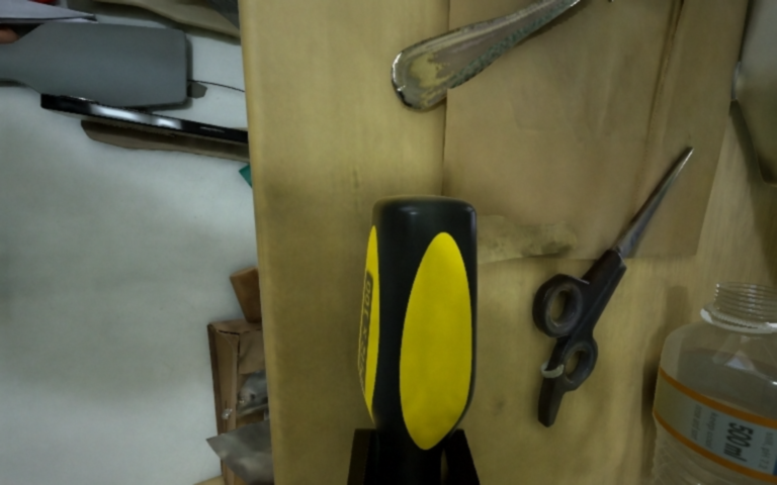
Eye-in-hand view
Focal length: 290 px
Query: How much space is there between your fingertips and the metal utensil?
A: 119 millimetres
B: 27 millimetres
C: 251 millimetres
D: 57 millimetres
Result: A
Query: how far sideways is the black scissors at (578, 305) from the tool tip
A: left by 83 millimetres
B: right by 83 millimetres
Result: B
Query: Checking: how far is the black scissors at (578, 305) from my camera right now?
A: 134 millimetres
B: 404 millimetres
C: 193 millimetres
D: 279 millimetres
Result: A
Query: As viewed from the wrist camera, by how much is the black scissors at (578, 305) above or below the gripper's line?
A: up by 24 millimetres
B: down by 24 millimetres
Result: A
